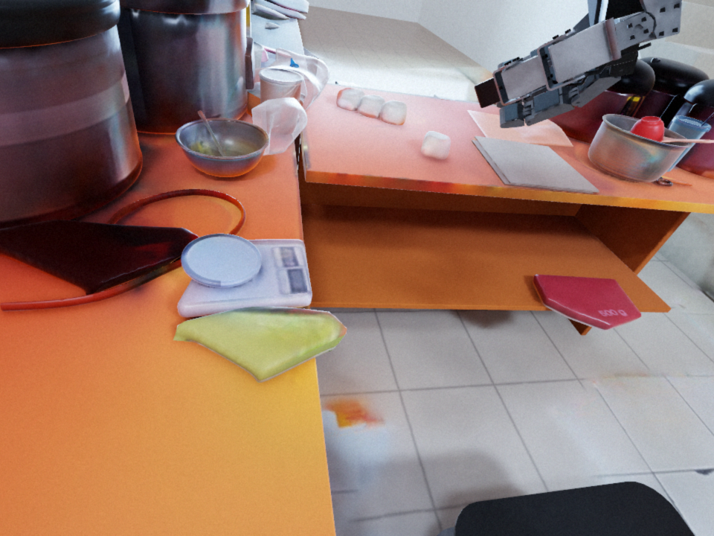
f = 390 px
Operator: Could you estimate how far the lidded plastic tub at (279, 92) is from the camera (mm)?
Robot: 994 mm
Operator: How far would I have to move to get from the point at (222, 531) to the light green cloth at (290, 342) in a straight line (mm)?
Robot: 218 mm
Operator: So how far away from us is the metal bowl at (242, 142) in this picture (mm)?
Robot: 929 mm
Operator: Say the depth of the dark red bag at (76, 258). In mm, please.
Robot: 554 mm
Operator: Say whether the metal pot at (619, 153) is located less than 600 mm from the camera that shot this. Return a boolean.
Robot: false
